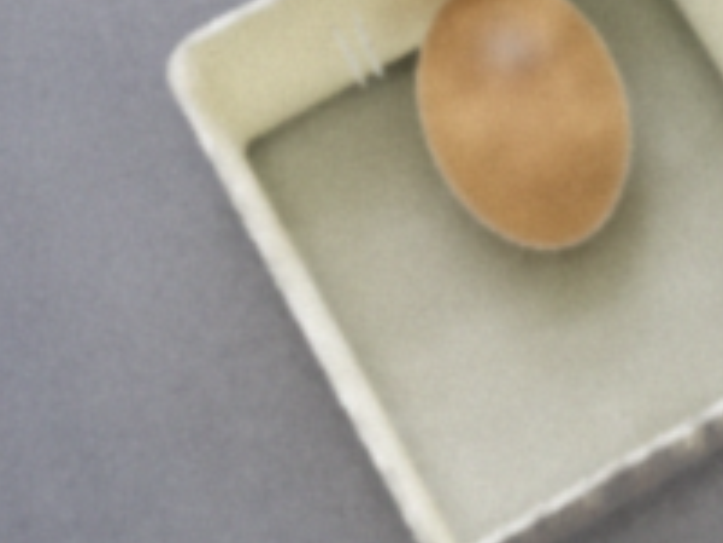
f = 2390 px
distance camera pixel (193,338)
I'd say 534mm.
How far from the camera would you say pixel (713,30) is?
Looks like 509mm.
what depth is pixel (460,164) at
I'd estimate 497mm.
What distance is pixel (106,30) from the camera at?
Around 551mm.
